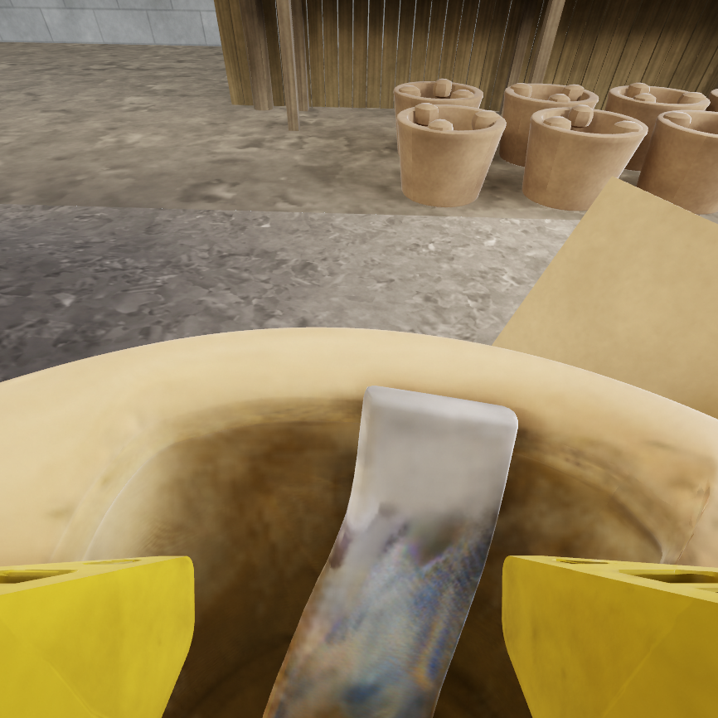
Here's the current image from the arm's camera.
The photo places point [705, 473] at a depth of 0.091m.
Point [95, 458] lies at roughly 0.087m from the camera.
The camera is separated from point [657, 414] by 0.102m.
